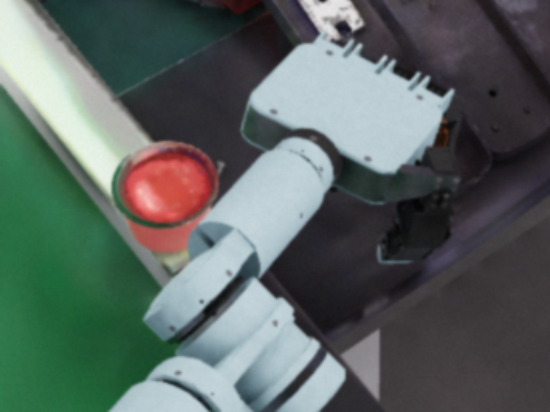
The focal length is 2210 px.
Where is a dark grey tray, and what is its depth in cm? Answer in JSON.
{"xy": [470, 61], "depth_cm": 164.7}
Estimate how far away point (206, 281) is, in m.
1.231
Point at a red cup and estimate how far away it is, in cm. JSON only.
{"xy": [163, 219], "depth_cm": 151.6}
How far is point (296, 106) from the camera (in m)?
1.394
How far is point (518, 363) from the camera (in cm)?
242.5
